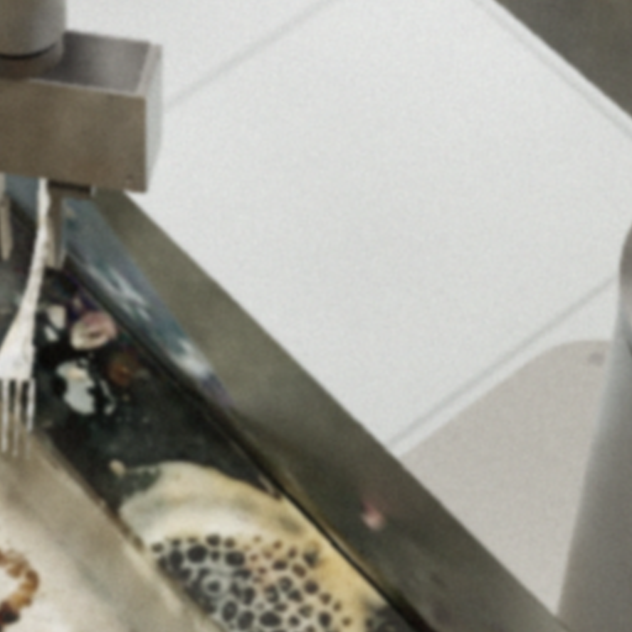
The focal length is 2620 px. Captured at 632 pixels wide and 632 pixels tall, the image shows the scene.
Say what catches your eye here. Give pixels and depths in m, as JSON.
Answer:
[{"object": "steel fork", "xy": [20, 334], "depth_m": 1.503}]

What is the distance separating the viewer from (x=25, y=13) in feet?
4.329

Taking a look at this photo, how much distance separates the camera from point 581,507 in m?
1.633

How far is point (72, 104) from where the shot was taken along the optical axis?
4.482 ft

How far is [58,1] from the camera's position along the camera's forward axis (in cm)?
133.0
